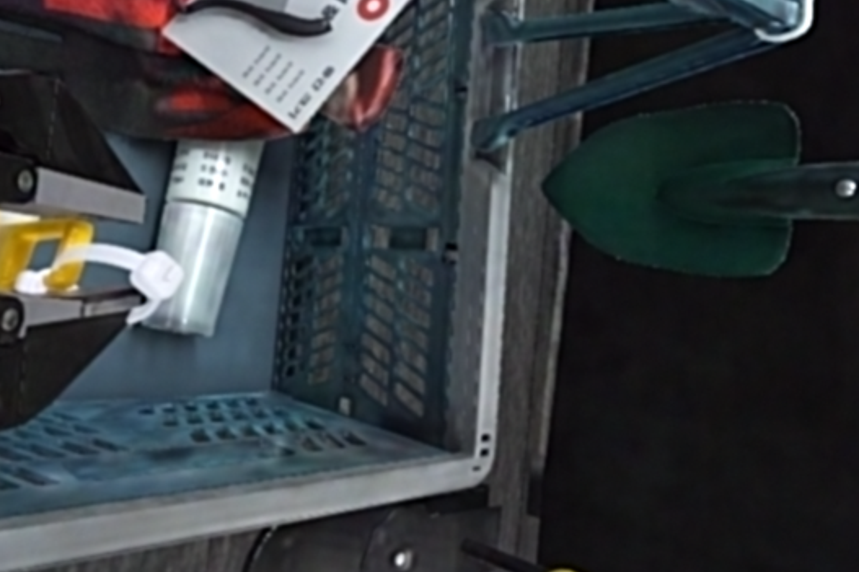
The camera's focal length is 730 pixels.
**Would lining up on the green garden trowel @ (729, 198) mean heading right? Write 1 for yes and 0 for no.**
1

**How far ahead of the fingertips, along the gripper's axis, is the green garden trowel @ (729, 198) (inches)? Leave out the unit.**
4.6

